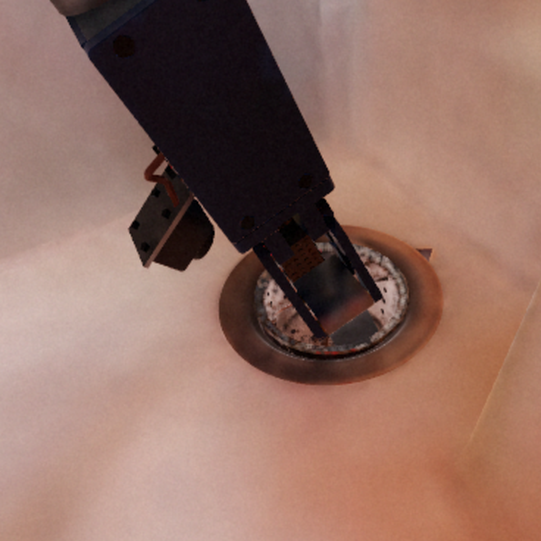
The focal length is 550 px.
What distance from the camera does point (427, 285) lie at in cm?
27.3

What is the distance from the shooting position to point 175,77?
14.1 centimetres

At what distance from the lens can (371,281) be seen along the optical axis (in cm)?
21.1

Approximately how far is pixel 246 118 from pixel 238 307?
0.452 feet

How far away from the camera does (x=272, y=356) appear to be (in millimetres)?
252

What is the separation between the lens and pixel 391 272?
0.936 ft

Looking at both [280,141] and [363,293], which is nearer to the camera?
[280,141]

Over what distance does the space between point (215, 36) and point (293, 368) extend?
0.15 metres

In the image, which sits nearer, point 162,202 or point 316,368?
point 162,202

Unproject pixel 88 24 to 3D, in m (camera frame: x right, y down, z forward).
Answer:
(-0.046, -0.062, 0.140)

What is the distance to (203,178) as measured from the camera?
162 mm

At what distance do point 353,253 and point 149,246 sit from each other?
0.08 metres

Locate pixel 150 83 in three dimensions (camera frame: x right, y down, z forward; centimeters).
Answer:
(-3.0, -4.7, 13.9)

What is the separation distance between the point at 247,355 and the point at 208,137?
128mm

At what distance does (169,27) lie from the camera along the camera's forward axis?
13.3 cm

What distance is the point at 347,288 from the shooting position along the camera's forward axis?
0.22 m

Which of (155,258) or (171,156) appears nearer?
(171,156)
